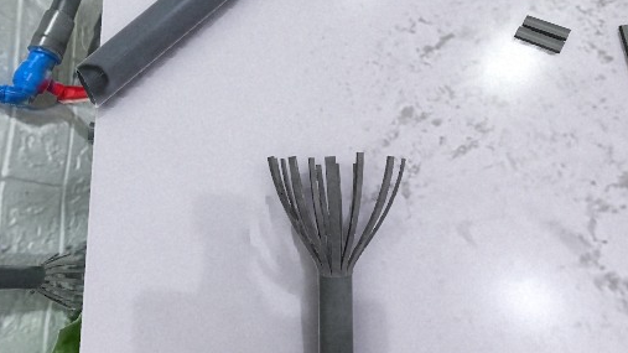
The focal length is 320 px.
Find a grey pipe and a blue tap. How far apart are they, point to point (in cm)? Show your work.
Grey pipe: pixel (333, 266), depth ≈ 15.7 cm
Blue tap: pixel (31, 79), depth ≈ 36.8 cm
Difference across the image ≈ 37.3 cm
Depth difference = 36.8 - 15.7 = 21.1 cm
Distance = √(difference across the image² + depth difference²) = √(37.3² + 21.1²) = 42.9 cm
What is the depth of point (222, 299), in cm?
19.3
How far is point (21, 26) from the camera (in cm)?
40.9
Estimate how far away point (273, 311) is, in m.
0.188
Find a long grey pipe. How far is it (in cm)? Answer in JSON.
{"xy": [190, 8], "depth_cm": 22.1}
